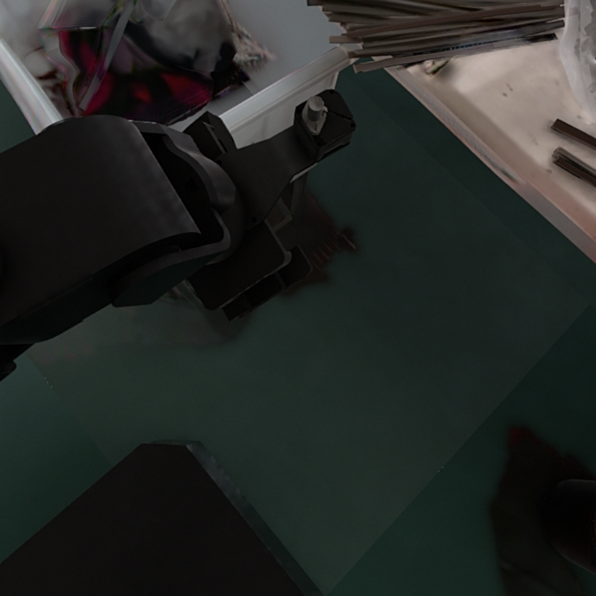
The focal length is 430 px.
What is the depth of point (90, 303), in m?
0.191
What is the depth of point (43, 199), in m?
0.159
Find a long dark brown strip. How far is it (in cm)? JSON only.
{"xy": [582, 140], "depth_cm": 52.4}
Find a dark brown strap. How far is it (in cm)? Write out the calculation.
Pixel: (396, 27)
Edges: (340, 34), (552, 5)
Apparent size = sqrt((552 - 340)**2 + (34 - 5)**2) = 214 px
Physical size ~ 29.4 cm
Distance from the camera = focal length * physical size / apparent size = 430 * 29.4 / 214 = 59.1 cm
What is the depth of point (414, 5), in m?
0.560
